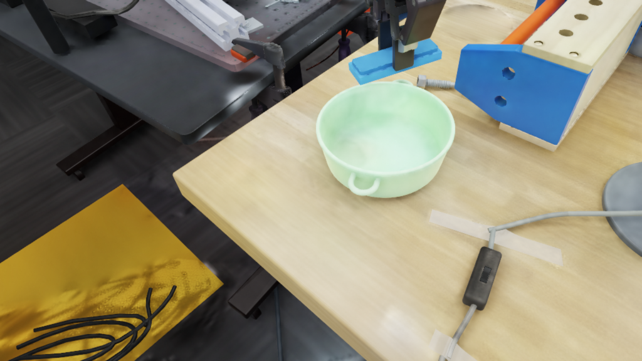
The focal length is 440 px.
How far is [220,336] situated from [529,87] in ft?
3.320

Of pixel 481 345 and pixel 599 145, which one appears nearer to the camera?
pixel 481 345

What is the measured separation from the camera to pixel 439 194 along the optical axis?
1.628 feet

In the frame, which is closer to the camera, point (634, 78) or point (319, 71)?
point (634, 78)

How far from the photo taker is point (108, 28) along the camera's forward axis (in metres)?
0.774

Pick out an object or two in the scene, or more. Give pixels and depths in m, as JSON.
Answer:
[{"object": "inline rocker switch", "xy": [481, 268], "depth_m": 0.413}, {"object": "lamp cord", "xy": [505, 227], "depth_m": 0.452}, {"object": "green bowl", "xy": [372, 135], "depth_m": 0.563}, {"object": "grey screw", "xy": [437, 83], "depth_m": 0.614}, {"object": "toy workbench", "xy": [563, 43], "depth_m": 0.464}]

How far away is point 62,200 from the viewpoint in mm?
1573

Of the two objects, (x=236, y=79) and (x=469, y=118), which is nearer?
(x=469, y=118)

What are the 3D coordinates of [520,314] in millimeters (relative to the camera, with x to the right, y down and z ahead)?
(180, 121, 398)

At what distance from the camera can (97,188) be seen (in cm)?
159.9

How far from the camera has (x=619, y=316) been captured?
1.281 ft

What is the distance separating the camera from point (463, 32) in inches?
27.97

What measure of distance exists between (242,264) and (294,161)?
0.865m

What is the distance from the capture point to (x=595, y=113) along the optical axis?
563 mm

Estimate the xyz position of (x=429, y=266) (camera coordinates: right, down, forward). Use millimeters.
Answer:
(107, 85, 437)

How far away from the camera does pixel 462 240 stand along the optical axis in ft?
1.489

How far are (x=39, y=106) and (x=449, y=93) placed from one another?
6.468 ft

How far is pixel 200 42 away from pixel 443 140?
43.2 centimetres
